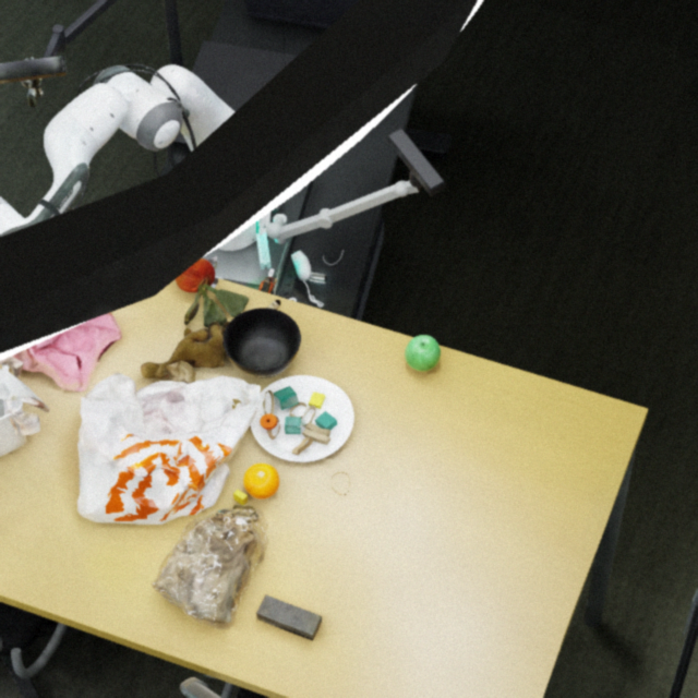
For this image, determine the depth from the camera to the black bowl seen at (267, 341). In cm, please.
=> 438
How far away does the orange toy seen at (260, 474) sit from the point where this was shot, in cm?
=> 411
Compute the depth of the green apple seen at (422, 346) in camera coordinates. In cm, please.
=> 429
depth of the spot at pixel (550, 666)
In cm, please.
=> 391
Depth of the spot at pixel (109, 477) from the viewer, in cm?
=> 405
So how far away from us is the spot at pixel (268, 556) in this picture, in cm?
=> 406
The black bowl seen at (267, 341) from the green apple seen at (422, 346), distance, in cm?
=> 35
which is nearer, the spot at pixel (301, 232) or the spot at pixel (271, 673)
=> spot at pixel (271, 673)
